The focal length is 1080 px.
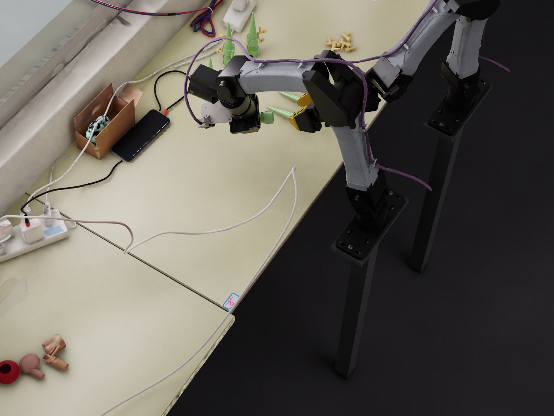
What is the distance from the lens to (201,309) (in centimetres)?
229.1

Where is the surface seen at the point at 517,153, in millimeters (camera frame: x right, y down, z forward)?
(777, -176, 3489)

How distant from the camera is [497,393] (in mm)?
3007

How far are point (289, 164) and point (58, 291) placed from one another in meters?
0.606

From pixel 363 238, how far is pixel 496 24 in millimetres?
1708

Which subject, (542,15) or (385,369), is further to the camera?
(542,15)

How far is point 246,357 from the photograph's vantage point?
120.06 inches

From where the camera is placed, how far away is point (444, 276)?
321.8cm

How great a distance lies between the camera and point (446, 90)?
3634 mm

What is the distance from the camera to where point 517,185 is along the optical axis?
341.6 centimetres

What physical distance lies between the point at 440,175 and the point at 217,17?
0.708 metres

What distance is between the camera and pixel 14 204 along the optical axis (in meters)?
2.430

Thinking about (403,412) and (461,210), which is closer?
(403,412)

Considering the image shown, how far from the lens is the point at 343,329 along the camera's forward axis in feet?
9.228

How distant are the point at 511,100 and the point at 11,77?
1805mm

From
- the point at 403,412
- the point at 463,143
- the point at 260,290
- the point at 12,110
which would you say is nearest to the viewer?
the point at 12,110

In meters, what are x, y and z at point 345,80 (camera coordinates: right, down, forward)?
(0.135, -0.250, 2.126)
